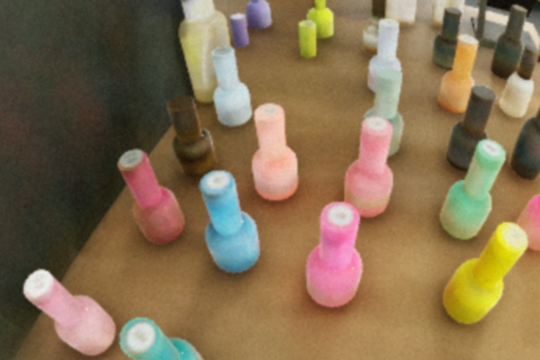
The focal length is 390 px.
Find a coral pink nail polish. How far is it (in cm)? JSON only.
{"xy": [274, 172], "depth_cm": 24.5}
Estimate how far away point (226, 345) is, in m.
0.209
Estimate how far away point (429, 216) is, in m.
0.241
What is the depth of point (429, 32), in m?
0.397
